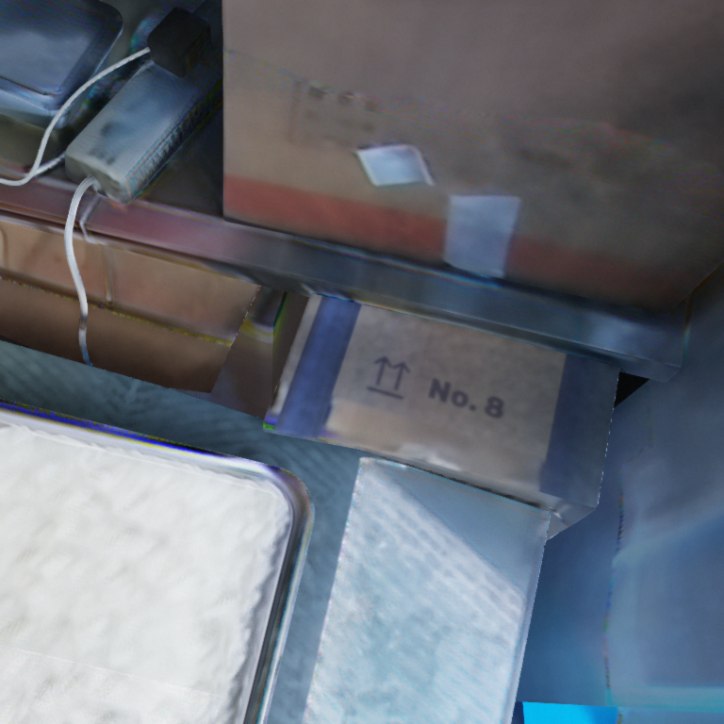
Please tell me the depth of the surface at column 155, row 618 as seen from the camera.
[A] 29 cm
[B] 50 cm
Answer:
B
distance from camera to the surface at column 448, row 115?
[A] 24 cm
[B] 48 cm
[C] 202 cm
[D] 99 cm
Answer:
B
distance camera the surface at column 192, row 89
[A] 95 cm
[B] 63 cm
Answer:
B
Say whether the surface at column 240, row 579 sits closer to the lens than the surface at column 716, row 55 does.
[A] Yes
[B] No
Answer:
B
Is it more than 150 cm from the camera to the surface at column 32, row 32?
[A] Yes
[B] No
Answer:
B
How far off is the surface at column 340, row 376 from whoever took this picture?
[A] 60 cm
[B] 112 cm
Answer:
A
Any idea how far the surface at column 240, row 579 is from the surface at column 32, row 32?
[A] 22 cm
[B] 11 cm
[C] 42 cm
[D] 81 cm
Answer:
C
